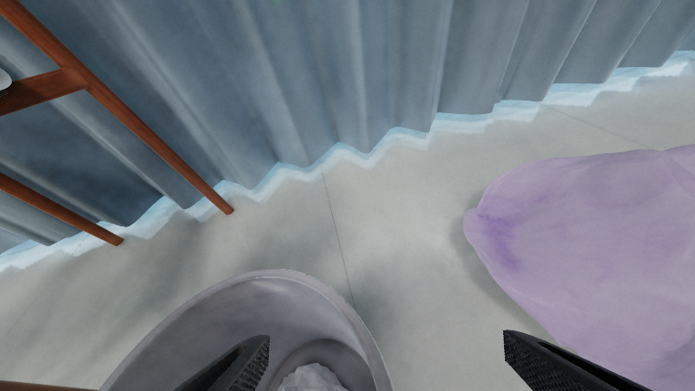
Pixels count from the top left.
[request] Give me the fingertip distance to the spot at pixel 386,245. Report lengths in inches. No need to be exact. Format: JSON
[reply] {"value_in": 16}
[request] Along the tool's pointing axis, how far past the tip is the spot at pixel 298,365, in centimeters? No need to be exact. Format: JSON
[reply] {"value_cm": 28}
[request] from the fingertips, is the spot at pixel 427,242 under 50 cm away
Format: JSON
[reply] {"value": true}
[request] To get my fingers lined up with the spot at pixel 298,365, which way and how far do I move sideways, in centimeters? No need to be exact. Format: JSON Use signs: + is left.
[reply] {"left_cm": 9}
